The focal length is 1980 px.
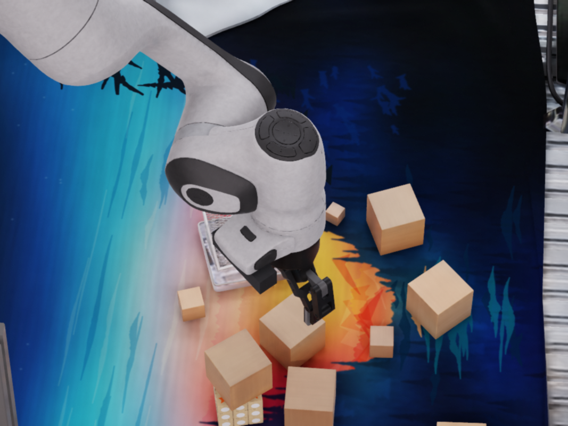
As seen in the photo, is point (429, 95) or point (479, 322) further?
point (429, 95)

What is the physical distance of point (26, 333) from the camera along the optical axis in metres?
2.536

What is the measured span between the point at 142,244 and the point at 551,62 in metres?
0.638

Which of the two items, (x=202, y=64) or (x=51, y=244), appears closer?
(x=202, y=64)

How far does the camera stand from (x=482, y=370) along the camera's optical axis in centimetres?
249.7

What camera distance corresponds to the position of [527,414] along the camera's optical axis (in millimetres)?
2460

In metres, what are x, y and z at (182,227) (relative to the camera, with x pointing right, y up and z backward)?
(-0.135, -0.019, -2.627)

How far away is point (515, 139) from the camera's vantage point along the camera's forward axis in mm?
2703

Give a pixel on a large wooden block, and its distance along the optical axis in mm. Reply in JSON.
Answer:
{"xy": [447, 292], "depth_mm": 2494}

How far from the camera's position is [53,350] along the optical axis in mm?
2521

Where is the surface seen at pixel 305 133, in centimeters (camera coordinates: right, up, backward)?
(2.4, 8.7, -216.8)

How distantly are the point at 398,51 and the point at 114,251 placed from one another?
1.682ft

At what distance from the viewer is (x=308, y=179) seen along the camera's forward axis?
217.7cm

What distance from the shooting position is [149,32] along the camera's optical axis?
7.021 ft

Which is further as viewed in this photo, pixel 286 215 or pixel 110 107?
pixel 110 107

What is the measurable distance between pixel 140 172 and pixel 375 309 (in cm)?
38.3

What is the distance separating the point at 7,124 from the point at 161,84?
0.221m

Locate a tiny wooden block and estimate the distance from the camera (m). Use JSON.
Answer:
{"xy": [334, 217], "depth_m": 2.612}

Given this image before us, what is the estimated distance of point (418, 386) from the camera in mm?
2485
